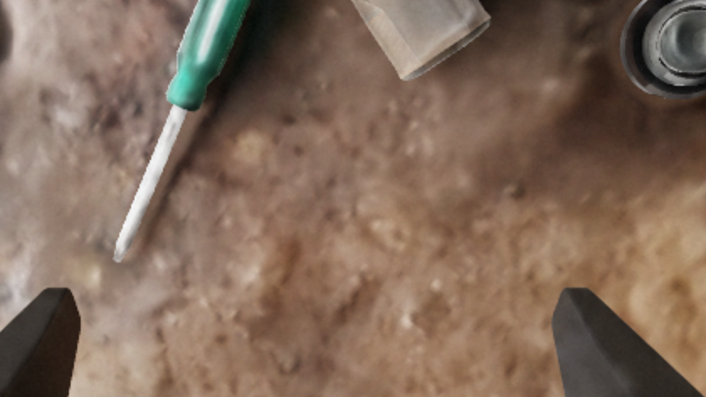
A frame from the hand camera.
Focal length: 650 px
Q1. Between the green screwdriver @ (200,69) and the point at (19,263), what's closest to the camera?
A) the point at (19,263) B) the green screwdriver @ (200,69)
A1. B) the green screwdriver @ (200,69)

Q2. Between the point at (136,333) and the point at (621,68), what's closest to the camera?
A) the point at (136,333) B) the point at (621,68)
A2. B) the point at (621,68)

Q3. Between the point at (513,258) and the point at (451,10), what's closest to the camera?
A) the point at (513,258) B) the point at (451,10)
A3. B) the point at (451,10)

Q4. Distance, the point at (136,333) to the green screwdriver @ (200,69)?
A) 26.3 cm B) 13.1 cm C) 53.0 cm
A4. B) 13.1 cm

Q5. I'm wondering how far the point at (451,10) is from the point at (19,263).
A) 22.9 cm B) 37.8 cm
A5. A) 22.9 cm

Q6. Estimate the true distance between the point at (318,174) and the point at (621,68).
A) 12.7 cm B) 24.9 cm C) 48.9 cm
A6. A) 12.7 cm

